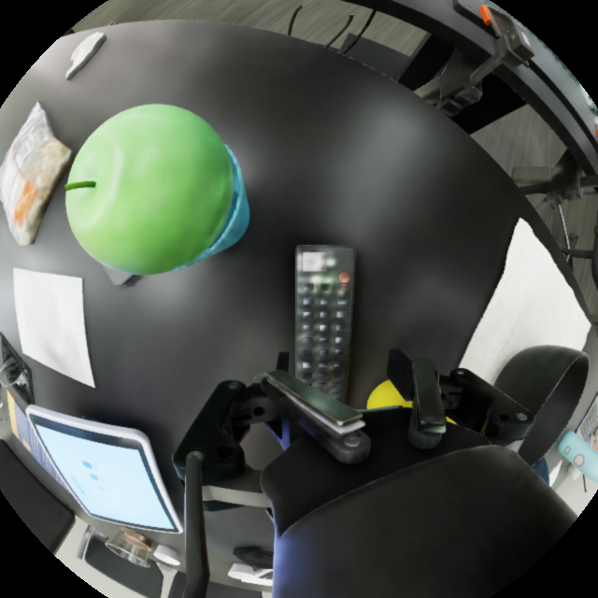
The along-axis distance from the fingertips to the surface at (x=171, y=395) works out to 42 millimetres.
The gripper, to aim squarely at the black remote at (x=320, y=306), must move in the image up.
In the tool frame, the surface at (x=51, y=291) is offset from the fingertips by 329 millimetres to the left, 48 millimetres up and 36 millimetres forward.
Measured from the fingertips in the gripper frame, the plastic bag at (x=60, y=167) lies 302 millimetres to the left, 193 millimetres up and 26 millimetres forward.
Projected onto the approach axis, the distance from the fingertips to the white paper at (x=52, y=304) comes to 36 millimetres.
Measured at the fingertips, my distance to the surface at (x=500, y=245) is 220 millimetres.
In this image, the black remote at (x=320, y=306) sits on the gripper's left.
